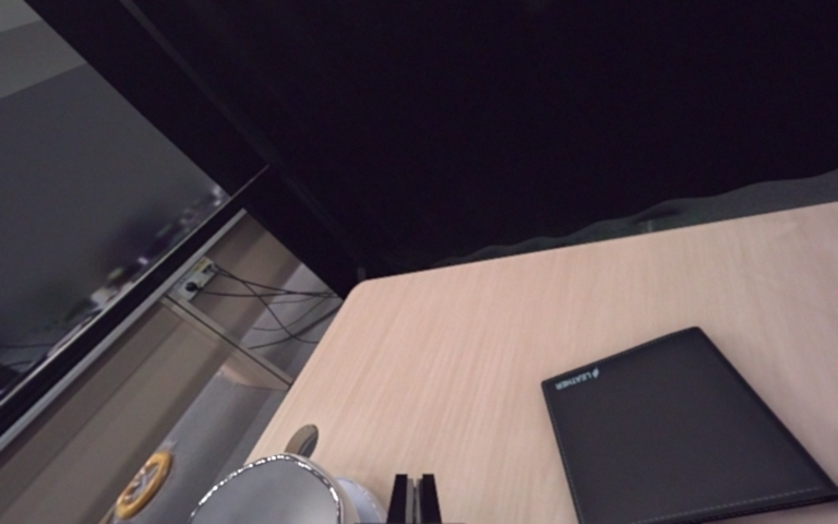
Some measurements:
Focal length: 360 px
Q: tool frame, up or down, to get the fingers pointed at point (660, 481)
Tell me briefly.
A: You'd move down.
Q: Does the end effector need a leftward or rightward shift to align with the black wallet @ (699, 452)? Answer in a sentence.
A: Aligning the TCP with the black wallet @ (699, 452) requires a shift to the right.
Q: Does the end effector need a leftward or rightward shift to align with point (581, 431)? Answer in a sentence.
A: Aligning the TCP with point (581, 431) requires a shift to the right.
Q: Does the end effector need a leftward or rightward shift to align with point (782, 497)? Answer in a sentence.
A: Aligning the TCP with point (782, 497) requires a shift to the right.
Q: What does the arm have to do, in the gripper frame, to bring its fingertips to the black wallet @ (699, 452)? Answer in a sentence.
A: The gripper should go 14.8 cm right, 2.1 cm down and 5.7 cm forward.
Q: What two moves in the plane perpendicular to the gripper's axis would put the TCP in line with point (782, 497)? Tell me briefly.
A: Move the gripper 16.4 cm right and 2.4 cm down.
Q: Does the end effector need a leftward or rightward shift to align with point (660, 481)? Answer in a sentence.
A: Aligning the TCP with point (660, 481) requires a shift to the right.
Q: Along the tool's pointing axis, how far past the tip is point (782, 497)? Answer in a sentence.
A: Point (782, 497) lies ahead of the gripper tips, along the gripper axis, by 3.0 cm.
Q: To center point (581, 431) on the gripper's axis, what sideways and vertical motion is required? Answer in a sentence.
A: It's 10.4 cm right and 3.3 cm down in the gripper's frame.
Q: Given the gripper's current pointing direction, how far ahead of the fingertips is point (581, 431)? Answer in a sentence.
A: Along the gripper's pointing direction, point (581, 431) lies ahead of the fingertips by 9.6 cm.
